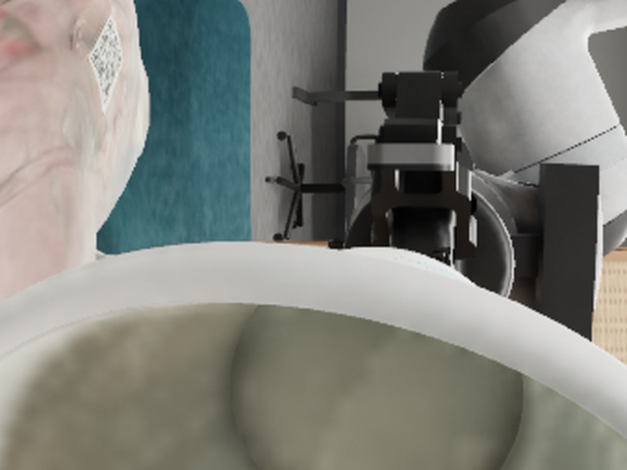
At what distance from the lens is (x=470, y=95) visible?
0.38 meters

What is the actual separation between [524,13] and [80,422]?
1.139 ft

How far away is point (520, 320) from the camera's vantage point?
0.03 meters

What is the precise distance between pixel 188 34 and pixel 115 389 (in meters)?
0.59

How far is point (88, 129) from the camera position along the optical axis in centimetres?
35.6

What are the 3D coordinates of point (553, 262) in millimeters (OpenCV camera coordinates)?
(109, 12, 289)

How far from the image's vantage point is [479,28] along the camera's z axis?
35.6 centimetres

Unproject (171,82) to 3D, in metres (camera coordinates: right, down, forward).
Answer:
(-0.130, -0.137, 0.589)

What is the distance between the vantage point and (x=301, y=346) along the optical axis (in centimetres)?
11.4

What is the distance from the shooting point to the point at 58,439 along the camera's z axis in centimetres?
6.5

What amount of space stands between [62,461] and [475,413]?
7.0cm

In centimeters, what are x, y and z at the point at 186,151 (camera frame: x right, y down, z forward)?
(-12.2, -8.0, 63.0)

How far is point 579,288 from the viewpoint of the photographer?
11.34 inches

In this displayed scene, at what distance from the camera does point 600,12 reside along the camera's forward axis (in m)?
0.35

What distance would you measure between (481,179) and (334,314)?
224 millimetres

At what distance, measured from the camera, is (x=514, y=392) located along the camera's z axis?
108 mm
